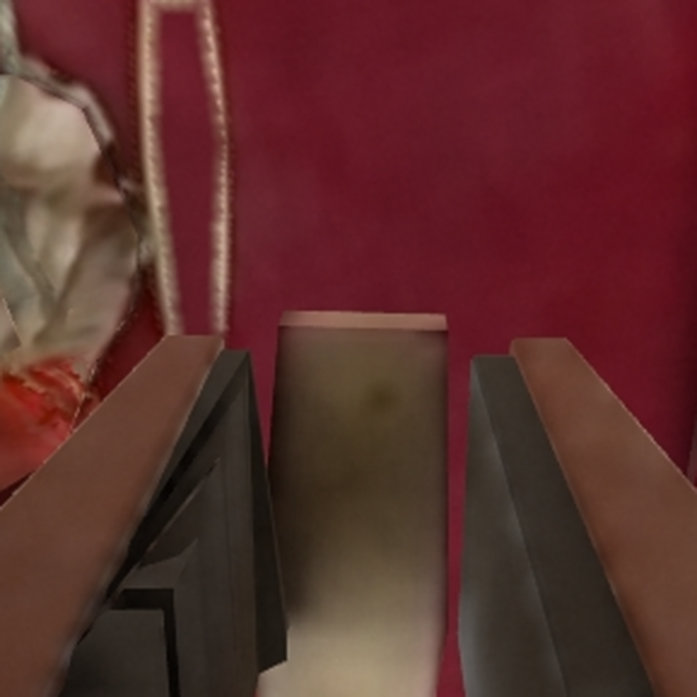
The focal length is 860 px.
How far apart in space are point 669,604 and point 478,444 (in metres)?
0.025

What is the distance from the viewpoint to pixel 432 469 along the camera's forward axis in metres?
0.067

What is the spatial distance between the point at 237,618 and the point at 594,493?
0.084 ft

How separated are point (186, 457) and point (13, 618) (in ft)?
0.052

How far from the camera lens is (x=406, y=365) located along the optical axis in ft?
0.211

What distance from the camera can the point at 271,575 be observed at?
0.066 metres

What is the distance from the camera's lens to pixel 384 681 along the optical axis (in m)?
0.074

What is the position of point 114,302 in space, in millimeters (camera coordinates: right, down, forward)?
(-48, -9, 183)

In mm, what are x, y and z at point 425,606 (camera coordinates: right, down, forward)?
(7, 22, 71)

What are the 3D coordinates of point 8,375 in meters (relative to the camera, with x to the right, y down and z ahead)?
(-0.068, 0.006, 0.181)

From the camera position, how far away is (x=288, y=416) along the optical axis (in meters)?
0.066

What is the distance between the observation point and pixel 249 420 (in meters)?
0.061

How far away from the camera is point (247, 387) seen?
6.0cm

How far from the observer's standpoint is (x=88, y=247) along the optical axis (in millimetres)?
173

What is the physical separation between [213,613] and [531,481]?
1.8 cm

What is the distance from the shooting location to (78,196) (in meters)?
0.172
